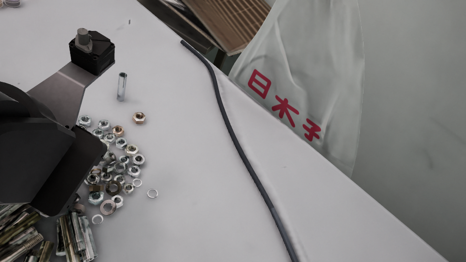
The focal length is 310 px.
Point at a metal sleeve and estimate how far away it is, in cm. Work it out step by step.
Position in the image: (73, 231)
Edges: (71, 212), (80, 252)
Size in pixels = √((80 − 71)² + (252 − 212)²) = 41 px
Real size ≈ 3.9 cm
Distance = focal length × real size ÷ size in pixels = 310 × 3.9 ÷ 41 = 29.5 cm
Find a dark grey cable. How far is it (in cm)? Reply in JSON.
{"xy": [289, 248], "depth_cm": 38.3}
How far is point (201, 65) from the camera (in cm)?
56.6
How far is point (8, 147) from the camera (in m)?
0.159
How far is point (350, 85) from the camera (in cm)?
46.4
